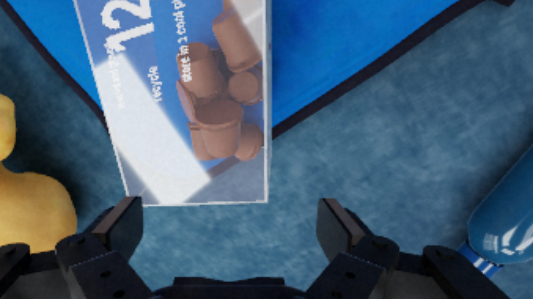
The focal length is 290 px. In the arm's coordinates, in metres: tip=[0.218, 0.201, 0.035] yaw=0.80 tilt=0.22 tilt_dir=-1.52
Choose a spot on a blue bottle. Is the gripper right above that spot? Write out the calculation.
Blue bottle: pixel (529, 208)
Spot straight below the gripper: (234, 197)
Error right in the picture ≈ 0.181 m
Error up in the picture ≈ -0.015 m
Picture right, in the arm's axes = (cos(yaw), sin(yaw)) = (cos(0.80), sin(0.80)) = (0.697, 0.717)
Picture up, in the arm's axes = (-sin(yaw), cos(yaw)) = (-0.717, 0.697)
Move = error right · picture right + error up · picture up = 0.181 · (0.697, 0.717) + (-0.015) · (-0.717, 0.697) = (0.137, 0.119) m
New position = tip + move = (0.218, 0.201) + (0.137, 0.119) = (0.355, 0.320) m
Length of the move = √(0.137² + 0.119²) = 0.181 m
Lined up (within 0.02 m)? 0.181 ≥ 0.02, so no
